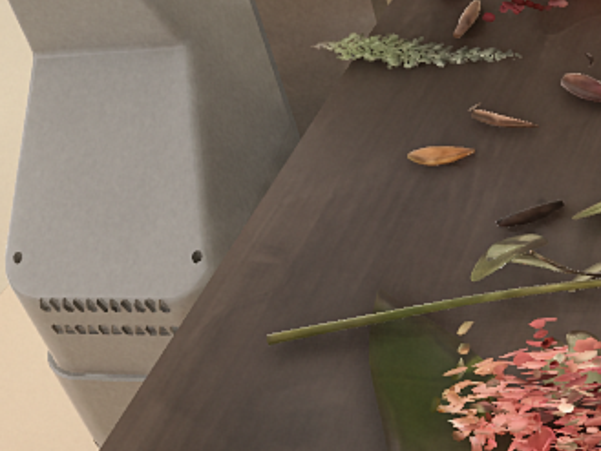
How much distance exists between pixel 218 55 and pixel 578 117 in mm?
685

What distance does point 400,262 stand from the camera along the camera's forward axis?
1.473 feet

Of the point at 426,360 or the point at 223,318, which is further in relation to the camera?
the point at 223,318

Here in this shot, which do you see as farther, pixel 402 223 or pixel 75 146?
pixel 75 146

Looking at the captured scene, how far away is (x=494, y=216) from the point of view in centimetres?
45.4

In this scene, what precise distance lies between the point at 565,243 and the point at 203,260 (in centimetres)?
63.5

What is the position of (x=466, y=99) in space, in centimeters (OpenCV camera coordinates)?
(7.2, -5.5, 51.6)

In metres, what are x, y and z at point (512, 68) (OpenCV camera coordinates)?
(0.094, -0.070, 0.525)

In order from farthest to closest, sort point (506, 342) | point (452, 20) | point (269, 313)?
point (452, 20)
point (269, 313)
point (506, 342)

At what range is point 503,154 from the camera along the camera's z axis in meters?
0.481

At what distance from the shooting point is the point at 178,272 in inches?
41.20

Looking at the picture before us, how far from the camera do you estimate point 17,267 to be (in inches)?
43.64

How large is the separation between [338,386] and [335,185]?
0.365ft

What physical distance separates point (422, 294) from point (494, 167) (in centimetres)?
7.4

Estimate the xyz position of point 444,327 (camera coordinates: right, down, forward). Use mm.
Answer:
(51, 36, 417)

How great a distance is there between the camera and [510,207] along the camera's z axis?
0.456 m

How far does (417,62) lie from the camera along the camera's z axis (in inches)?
21.43

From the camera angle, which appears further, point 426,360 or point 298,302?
point 298,302

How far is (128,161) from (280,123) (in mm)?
167

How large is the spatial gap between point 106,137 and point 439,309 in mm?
743

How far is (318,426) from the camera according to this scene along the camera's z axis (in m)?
0.399

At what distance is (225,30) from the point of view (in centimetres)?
115.5

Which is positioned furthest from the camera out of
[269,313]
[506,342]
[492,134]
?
[492,134]
